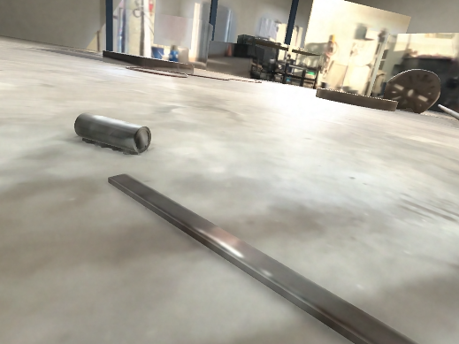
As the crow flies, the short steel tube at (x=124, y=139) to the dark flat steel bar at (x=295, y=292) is 23.9cm.
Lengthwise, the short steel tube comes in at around 8.7cm.
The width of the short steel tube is 3.0cm.
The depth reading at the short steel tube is 28.2cm.
